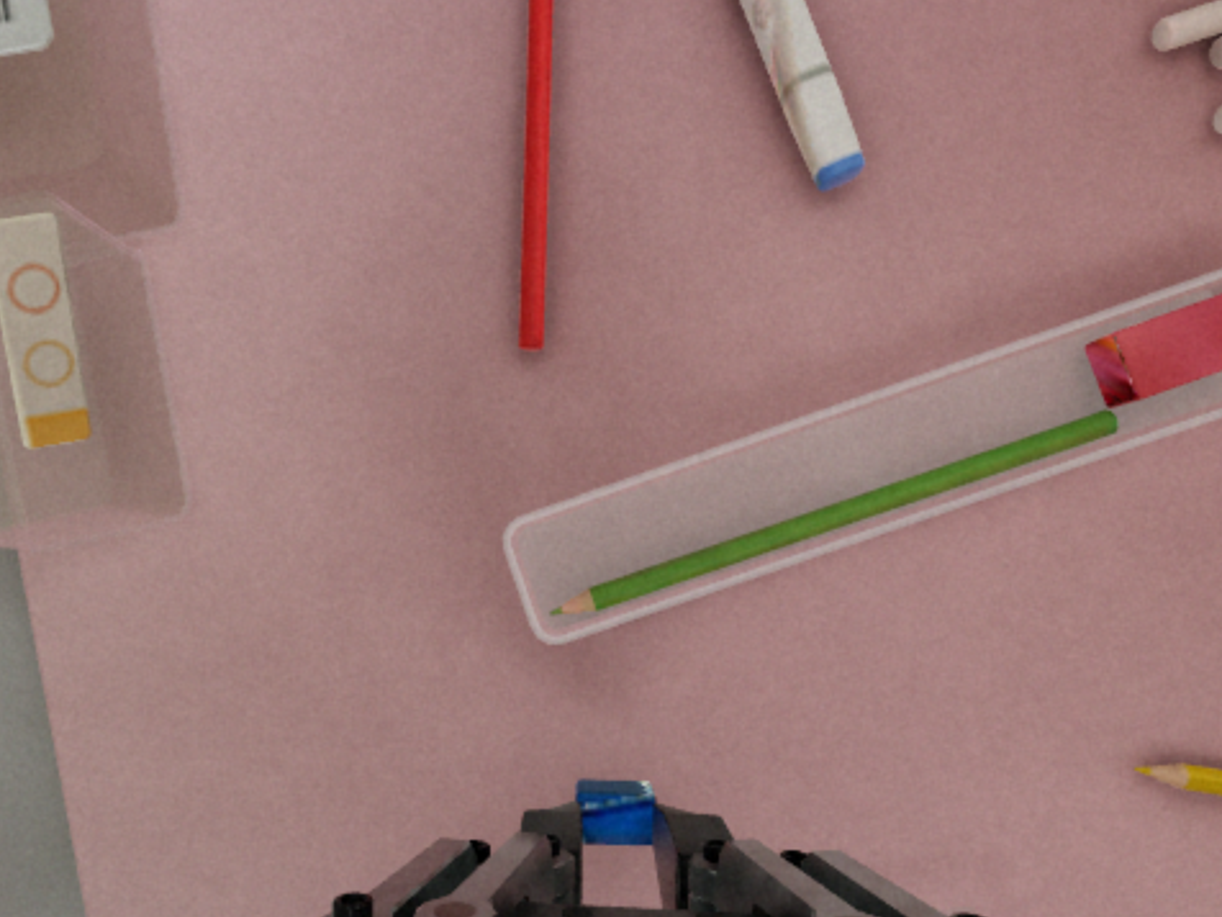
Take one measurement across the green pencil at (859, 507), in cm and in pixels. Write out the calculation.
True span ≈ 17.1 cm
Endpoints: (549, 614), (1116, 419)
Span in pixels = sqrt((1116 - 549)^2 + (614 - 419)^2) = 600 px
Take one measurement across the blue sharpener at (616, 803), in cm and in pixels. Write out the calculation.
True span ≈ 1.5 cm
Endpoints: (616, 780), (616, 845)
Span in pixels = 845 - 780 = 65 px
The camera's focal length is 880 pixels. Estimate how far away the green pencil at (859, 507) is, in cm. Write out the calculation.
Distance from the camera = focal length * true span / span in pixels = 880 * 17.1 / 600 = 25.1 cm
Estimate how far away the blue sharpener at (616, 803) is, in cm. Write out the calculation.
Distance from the camera = focal length * true span / span in pixels = 880 * 1.5 / 65 = 20.3 cm
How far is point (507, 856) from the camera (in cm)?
13.7
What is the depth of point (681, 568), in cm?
25.6
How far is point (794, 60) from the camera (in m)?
0.251
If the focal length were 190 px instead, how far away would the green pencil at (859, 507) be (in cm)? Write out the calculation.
Distance from the camera = focal length * true span / span in pixels = 190 * 17.1 / 600 = 5.4 cm
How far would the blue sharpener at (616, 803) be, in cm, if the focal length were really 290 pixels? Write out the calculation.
Distance from the camera = focal length * true span / span in pixels = 290 * 1.5 / 65 = 6.7 cm
